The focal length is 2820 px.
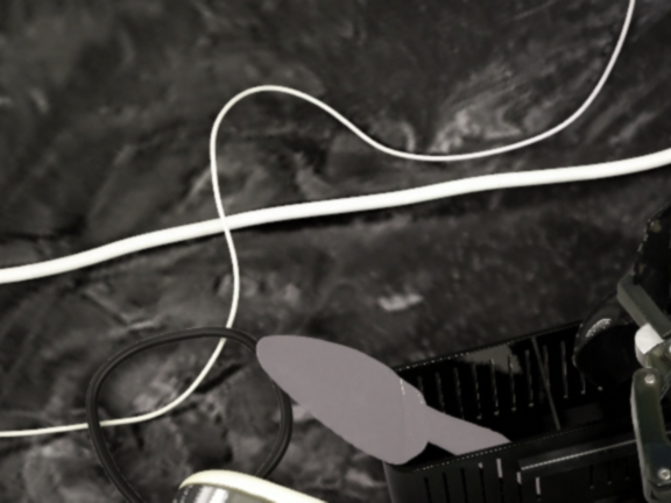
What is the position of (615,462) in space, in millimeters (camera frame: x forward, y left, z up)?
(1530, -152, -115)

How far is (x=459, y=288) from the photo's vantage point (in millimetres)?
1645

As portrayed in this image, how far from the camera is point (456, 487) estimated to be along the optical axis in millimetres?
1511

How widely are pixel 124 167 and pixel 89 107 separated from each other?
0.157ft

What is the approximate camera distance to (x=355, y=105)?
5.594 feet

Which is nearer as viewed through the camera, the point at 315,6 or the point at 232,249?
the point at 232,249

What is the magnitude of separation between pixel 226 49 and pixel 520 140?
0.630ft

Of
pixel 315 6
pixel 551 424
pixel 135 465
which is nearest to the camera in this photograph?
pixel 551 424

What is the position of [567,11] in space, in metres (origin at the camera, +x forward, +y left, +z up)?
(1.721, -0.142, 0.147)

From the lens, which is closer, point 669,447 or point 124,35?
point 669,447

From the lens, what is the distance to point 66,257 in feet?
5.454

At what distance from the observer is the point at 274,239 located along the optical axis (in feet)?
5.479

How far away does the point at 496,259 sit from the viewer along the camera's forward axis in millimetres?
1651

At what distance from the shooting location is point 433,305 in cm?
164.2

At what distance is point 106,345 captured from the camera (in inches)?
64.92

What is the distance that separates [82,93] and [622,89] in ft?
1.080

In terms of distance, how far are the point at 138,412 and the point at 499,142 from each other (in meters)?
0.271
